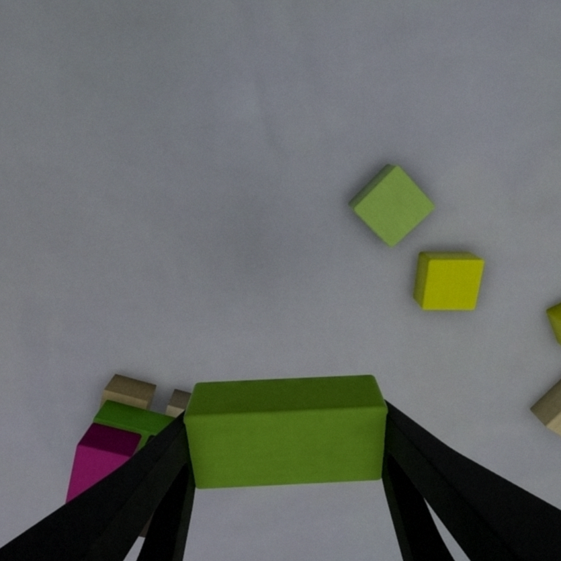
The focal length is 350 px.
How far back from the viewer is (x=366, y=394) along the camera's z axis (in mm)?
100

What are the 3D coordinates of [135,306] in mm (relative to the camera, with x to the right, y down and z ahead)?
(-81, 14, 200)

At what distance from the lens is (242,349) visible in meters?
0.210

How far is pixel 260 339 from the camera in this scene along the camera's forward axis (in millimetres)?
208

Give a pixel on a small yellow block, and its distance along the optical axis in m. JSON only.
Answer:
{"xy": [460, 289], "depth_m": 0.179}

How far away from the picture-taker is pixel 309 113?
0.538ft

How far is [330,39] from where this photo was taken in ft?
0.502

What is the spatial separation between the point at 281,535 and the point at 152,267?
0.220m

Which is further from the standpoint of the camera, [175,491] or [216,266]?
[216,266]

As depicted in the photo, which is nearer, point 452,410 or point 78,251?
point 78,251

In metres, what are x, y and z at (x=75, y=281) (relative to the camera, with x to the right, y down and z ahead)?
(-0.111, 0.000, 0.195)

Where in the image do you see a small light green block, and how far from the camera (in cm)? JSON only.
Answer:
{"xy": [385, 211], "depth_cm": 16.4}

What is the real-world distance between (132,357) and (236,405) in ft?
0.450

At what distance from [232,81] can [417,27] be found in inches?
3.36

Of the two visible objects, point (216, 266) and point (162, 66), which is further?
point (216, 266)

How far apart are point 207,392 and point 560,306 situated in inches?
7.90

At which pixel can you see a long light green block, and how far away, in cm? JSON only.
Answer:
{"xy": [332, 443], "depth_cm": 9.9}

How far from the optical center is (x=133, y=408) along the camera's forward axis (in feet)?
0.671

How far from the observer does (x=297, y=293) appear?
19.7cm

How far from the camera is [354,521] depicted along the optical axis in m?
0.261
